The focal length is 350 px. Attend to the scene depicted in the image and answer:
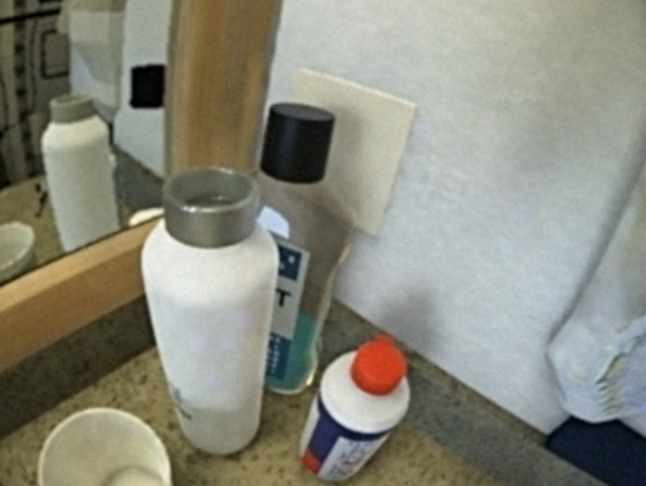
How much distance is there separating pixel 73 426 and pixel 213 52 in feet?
0.970

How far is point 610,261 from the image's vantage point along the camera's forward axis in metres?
0.149

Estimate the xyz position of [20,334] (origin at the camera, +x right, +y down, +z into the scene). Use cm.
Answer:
(-24.4, 7.1, 20.2)

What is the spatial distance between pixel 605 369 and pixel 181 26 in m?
0.375

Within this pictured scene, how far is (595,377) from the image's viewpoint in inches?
6.40

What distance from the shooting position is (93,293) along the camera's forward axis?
25.5 centimetres

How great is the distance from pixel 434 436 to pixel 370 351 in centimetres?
18.8

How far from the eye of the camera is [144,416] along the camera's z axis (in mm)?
282

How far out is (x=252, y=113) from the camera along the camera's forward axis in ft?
1.023

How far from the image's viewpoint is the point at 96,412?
0.185m

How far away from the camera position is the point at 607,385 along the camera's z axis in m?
0.161

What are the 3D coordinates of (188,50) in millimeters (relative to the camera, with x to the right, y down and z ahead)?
(-101, -145, 224)

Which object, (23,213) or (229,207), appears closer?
(229,207)

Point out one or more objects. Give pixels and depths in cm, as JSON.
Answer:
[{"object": "mug", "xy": [109, 454], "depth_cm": 20.7}, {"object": "dark blue slab", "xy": [599, 450], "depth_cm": 20.3}, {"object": "tall white bottle", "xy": [214, 210], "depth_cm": 14.7}]

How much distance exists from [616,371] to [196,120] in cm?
35.6

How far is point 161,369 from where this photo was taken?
1.085ft

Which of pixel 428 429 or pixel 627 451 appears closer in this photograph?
pixel 627 451
